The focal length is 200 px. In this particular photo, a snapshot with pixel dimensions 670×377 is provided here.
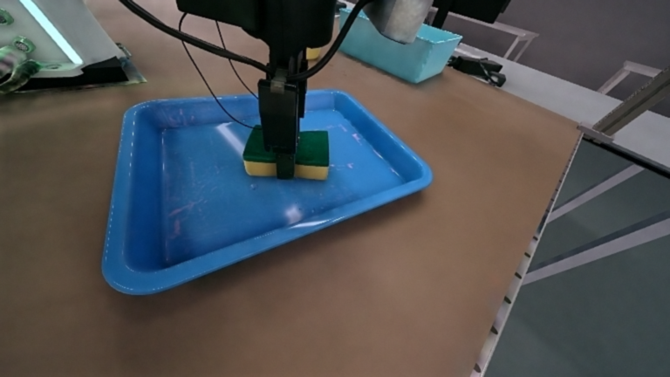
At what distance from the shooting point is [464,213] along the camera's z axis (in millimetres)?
269

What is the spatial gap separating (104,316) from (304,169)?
0.200 metres

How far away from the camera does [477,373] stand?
159 millimetres

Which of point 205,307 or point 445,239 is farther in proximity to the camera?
point 445,239

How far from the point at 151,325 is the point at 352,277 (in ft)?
0.513

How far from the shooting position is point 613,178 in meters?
1.004

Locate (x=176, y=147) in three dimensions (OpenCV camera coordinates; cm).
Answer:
(-20.6, -5.4, 26.0)

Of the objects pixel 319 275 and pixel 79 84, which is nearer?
pixel 319 275

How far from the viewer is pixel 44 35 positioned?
0.276 meters

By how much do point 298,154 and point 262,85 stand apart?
109mm

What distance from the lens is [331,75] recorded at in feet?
1.706

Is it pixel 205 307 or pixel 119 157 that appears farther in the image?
pixel 119 157

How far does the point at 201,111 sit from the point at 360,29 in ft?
1.778

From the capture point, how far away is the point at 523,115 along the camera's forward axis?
556 millimetres

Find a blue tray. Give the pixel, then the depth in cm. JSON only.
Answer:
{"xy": [189, 229], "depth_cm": 19.2}

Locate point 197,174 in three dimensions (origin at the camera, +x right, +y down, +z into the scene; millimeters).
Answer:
(-162, -16, 235)

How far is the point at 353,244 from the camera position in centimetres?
21.2

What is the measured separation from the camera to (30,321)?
13.6 cm
